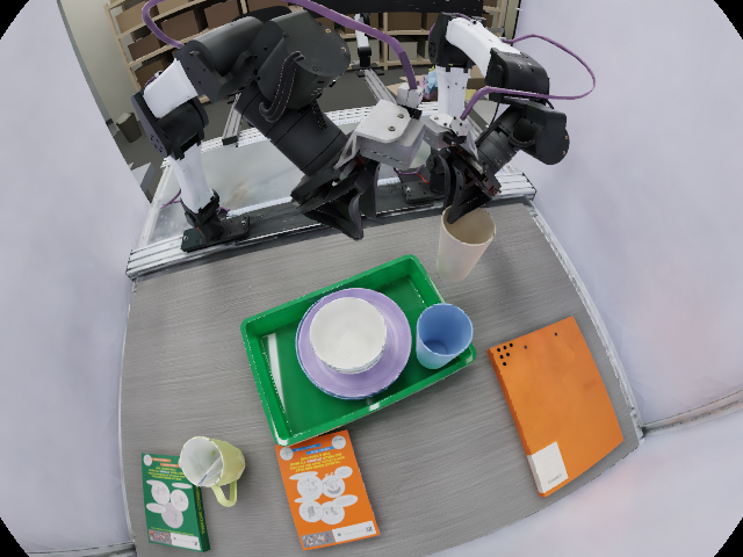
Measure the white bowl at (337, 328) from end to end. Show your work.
Physical size ≈ 12.1 cm
Edge pixels: (310, 334), (386, 334)
Size in the image = 386 − 310 = 76 px
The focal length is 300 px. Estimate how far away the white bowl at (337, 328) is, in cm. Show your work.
Distance = focal length × physical size / size in the image = 300 × 12.1 / 76 = 47.8 cm
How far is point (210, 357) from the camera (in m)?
0.562
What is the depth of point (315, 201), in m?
0.288
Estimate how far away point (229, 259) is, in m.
0.694
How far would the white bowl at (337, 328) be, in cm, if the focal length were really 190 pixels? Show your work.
Distance = focal length × physical size / size in the image = 190 × 12.1 / 76 = 30.2 cm
